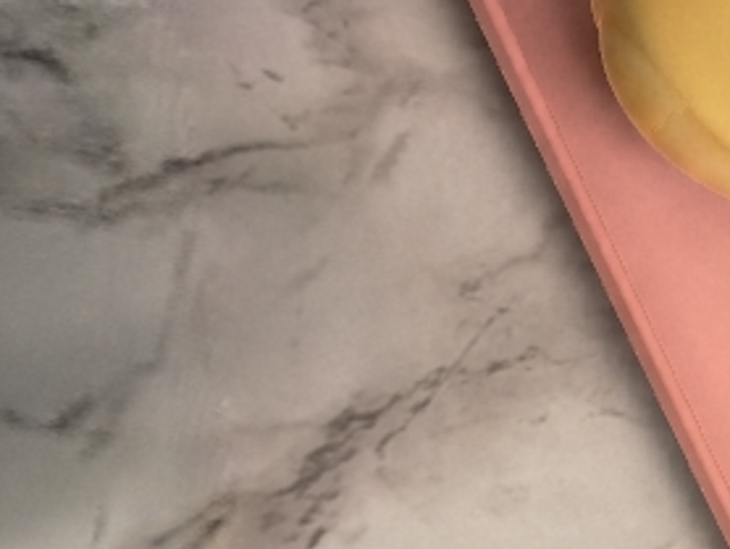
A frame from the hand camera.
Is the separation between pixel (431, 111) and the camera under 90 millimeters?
Nope.
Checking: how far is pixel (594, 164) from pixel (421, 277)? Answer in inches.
1.7
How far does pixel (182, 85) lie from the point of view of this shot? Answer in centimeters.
18.8
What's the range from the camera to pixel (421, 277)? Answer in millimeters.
189
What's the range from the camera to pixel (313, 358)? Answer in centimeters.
18.1
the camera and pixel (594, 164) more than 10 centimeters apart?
Yep.
